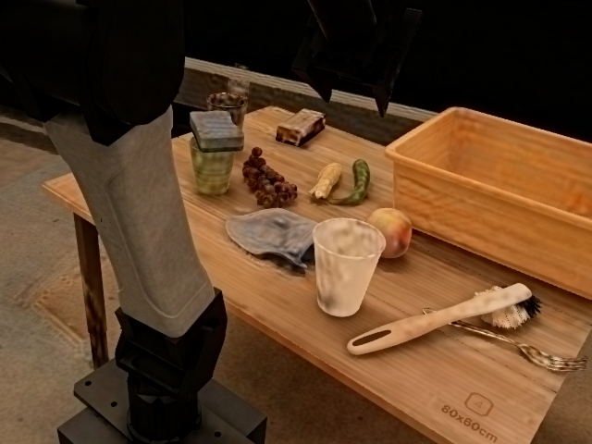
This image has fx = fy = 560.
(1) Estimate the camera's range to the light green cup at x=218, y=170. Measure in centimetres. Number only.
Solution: 89.7
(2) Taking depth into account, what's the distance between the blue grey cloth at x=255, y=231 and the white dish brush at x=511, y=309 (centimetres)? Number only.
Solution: 36.7
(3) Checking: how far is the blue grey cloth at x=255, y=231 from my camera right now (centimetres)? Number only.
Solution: 83.4
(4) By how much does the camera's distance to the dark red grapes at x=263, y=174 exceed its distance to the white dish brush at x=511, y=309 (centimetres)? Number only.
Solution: 23.5
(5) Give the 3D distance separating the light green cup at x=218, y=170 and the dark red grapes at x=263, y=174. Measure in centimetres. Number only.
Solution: 7.9
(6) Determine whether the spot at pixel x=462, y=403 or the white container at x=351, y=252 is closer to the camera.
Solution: spot at pixel x=462, y=403
